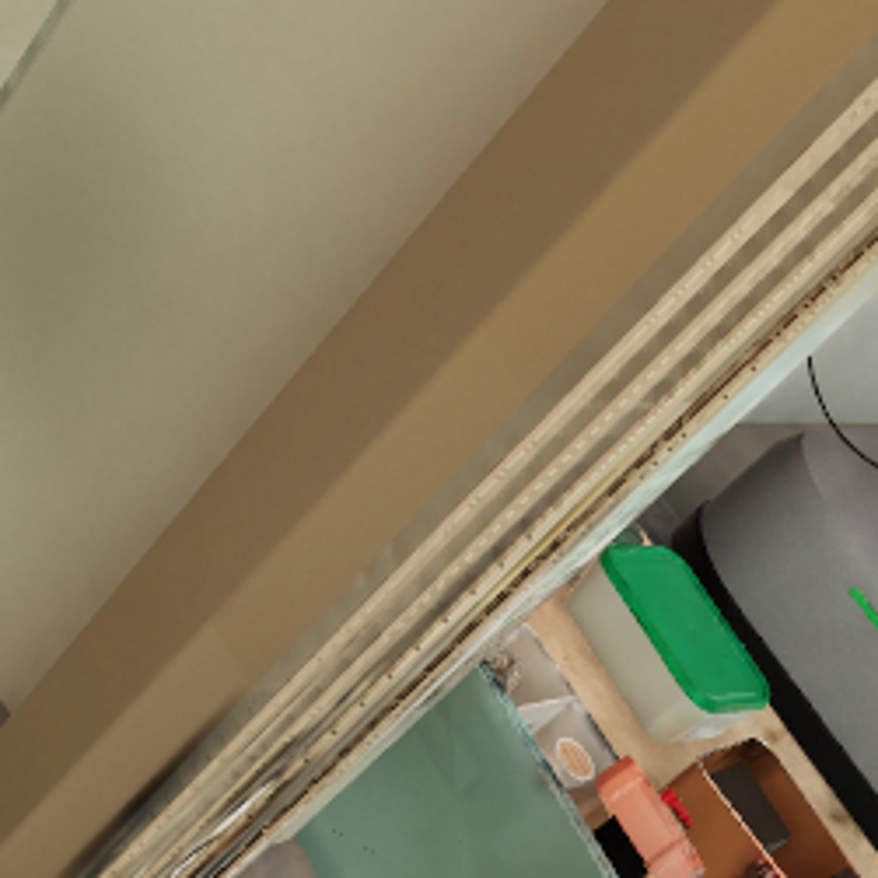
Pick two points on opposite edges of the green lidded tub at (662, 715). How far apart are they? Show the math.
Actual span ≈ 17.8 cm
Edges: (570, 594), (713, 734)
Span in pixels = √((713 - 570)² + (734 - 594)²) = 200 px
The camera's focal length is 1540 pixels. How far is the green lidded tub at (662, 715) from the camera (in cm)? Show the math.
Distance from the camera = focal length × actual span / span in pixels = 1540 × 17.8 / 200 = 137.1 cm
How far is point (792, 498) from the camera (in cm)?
168.0
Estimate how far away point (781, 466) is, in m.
1.714
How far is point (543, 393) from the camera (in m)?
0.622
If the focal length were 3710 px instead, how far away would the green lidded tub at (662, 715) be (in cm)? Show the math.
Distance from the camera = focal length × actual span / span in pixels = 3710 × 17.8 / 200 = 330.2 cm
